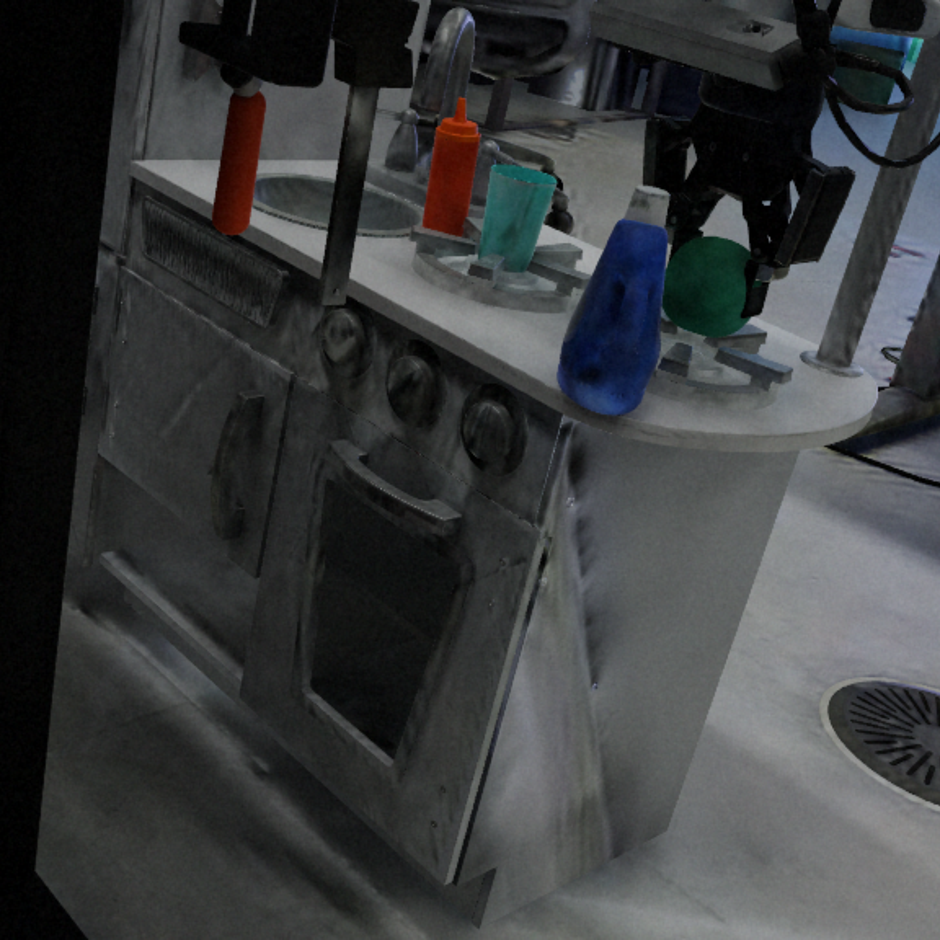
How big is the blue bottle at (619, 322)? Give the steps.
Real size ≈ 11.0 cm
Edge pixels: (590, 409), (652, 225)
Size in the image = sqrt((652 - 590)^2 + (409 - 225)^2) = 194 px
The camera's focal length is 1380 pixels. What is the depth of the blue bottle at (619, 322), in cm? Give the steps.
Distance from the camera = focal length * real size / size in the image = 1380 * 11.0 / 194 = 78.2 cm
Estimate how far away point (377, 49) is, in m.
0.699
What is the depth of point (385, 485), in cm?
93.1
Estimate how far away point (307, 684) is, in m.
1.077
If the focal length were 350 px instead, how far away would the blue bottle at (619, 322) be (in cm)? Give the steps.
Distance from the camera = focal length * real size / size in the image = 350 * 11.0 / 194 = 19.8 cm
